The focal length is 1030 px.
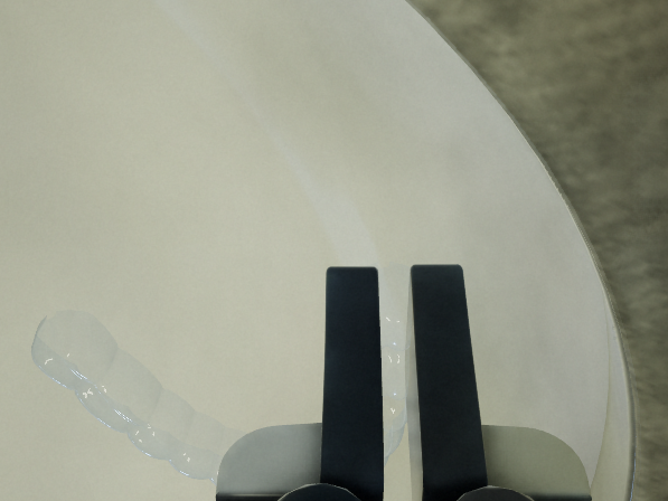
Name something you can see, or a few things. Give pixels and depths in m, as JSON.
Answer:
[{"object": "clear mouth guard", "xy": [57, 338], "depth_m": 0.146}]

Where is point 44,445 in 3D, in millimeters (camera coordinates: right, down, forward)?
(-107, 72, 382)

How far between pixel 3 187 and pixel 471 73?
180 mm

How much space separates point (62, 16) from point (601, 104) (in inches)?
7.21

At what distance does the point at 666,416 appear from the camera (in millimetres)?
166

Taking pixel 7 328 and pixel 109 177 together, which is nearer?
pixel 109 177

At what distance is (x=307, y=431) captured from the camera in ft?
0.401

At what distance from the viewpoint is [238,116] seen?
0.273 meters

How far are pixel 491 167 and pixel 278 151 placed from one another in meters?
0.078

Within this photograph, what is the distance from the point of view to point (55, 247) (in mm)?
331

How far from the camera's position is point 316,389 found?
323mm

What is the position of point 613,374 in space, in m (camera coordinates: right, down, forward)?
(0.051, 0.022, 0.185)

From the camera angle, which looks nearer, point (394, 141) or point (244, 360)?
point (394, 141)

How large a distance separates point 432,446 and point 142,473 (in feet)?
0.906

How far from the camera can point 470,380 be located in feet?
0.408

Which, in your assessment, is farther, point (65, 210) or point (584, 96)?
point (65, 210)

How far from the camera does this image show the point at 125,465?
1.234 ft

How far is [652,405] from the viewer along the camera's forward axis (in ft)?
0.539
